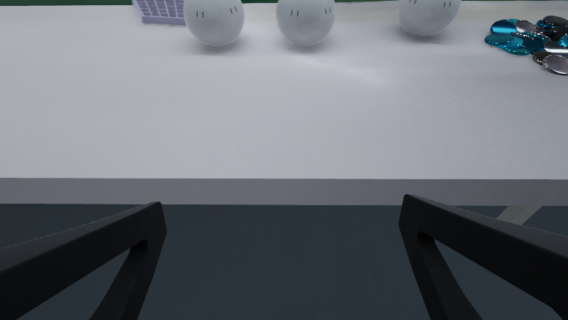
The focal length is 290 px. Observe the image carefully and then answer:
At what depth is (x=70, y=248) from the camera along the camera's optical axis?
0.063 meters

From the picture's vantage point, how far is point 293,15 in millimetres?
290

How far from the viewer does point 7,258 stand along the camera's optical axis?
54mm

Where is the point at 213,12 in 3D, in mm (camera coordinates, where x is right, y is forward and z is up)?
(-70, 288, 147)

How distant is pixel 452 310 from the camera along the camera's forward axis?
81 mm

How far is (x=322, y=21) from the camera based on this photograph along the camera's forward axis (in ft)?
0.965

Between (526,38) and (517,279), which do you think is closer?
(517,279)

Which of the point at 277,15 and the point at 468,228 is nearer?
the point at 468,228

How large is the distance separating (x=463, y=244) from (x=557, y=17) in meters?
0.437

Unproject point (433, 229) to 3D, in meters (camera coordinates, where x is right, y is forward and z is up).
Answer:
(0.044, 0.085, -0.020)

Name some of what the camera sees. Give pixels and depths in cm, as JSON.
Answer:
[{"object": "mirror disc", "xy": [490, 39], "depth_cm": 32.5}]

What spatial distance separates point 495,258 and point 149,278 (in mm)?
99

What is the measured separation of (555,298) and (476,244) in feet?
0.061

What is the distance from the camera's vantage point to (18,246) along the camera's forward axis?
0.197 ft

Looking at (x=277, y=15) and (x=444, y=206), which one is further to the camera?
(x=277, y=15)

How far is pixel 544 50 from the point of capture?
30.6 cm

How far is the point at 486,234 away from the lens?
0.064 m

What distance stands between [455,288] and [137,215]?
9.8 centimetres
